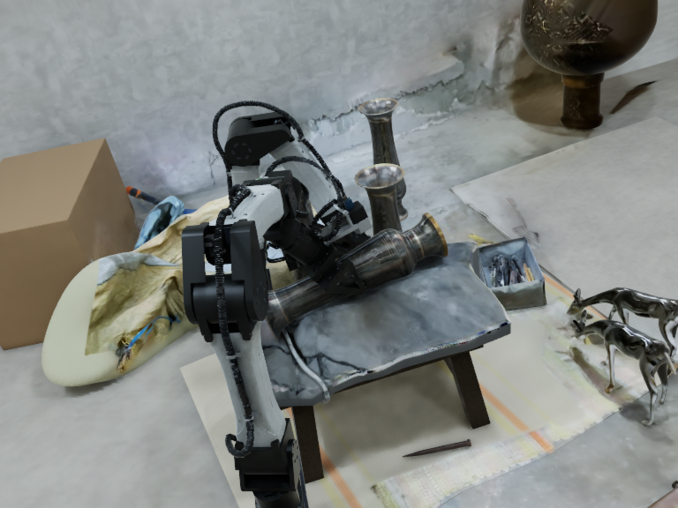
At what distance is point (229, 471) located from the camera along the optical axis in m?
1.243

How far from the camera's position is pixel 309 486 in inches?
46.70

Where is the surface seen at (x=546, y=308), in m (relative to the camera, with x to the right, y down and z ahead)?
(0.465, 0.122, 1.471)

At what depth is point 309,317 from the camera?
1132 mm

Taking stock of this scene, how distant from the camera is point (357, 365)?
107.9cm

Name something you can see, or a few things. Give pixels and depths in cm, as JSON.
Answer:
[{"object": "dark metal vase", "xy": [393, 264], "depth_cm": 112.9}]

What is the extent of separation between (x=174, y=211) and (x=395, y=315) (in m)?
0.802

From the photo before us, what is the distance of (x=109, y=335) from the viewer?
1.487 m

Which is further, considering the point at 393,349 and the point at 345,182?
the point at 345,182

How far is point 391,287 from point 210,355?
57.9 cm

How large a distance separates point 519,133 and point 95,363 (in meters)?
1.517

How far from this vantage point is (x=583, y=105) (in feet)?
6.893

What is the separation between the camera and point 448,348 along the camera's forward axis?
3.612 feet

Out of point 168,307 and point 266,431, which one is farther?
point 168,307

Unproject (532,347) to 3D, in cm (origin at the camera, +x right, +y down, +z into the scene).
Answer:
(40.9, 19.6, 137.9)

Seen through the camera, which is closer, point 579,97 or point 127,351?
point 127,351

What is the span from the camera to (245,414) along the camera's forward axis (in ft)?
2.861

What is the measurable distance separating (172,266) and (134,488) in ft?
1.863
